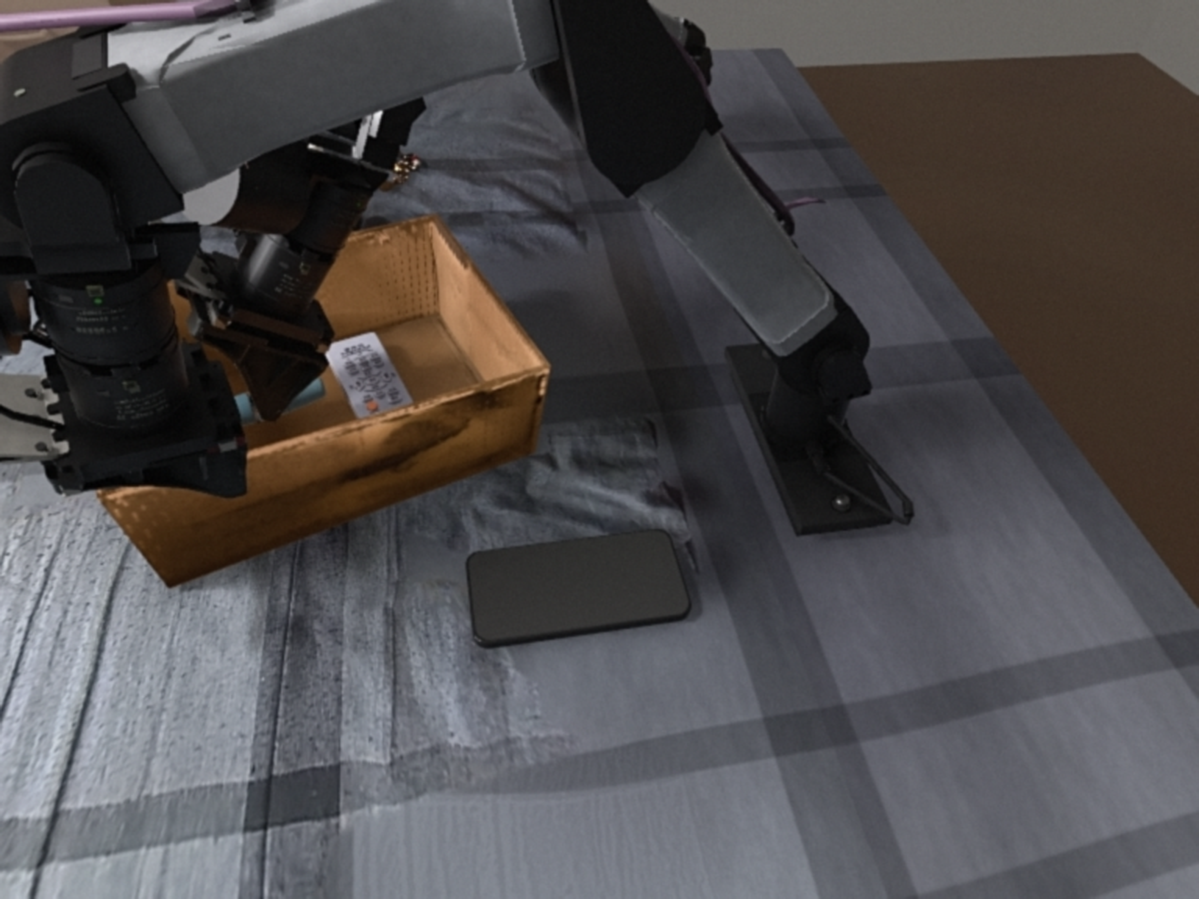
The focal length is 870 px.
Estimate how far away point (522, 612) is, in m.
0.61
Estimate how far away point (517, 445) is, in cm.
69.9
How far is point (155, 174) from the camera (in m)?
0.36
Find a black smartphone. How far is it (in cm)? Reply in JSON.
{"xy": [583, 590], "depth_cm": 62.0}
